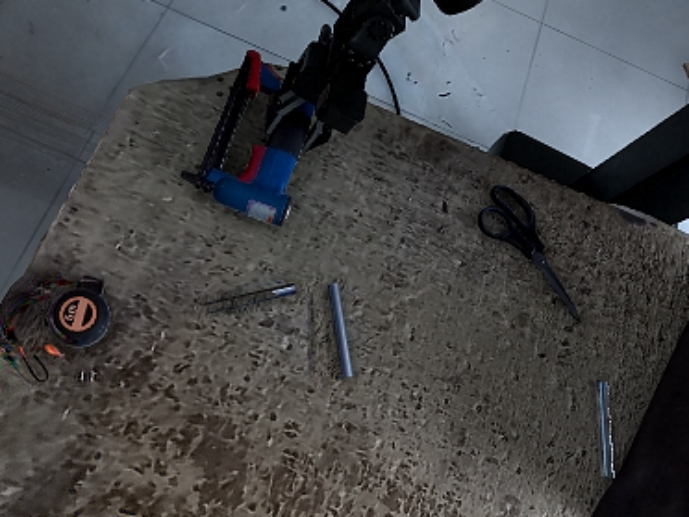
Q1. Between the black handled scissors @ 526,241 and the staple strip @ 606,445, how far is it, in inches? Tell me briefly.
A1. Estimated: 11.3 in.

Q2. What distance separates the black tape measure @ 73,310 from the spot at pixel 651,427, in inches? Tell me briefly.
A2. Somewhere around 29.0 in.

Q3. what depth is the black tape measure @ 73,310 at
In inches, please. Answer in a sentence.
A3. The depth is 25.1 in.

Q4. Which is further into the scene, the spot at pixel 276,210 or the black handled scissors @ 526,241? Answer in a sentence.
A4. The farther one is the black handled scissors @ 526,241.

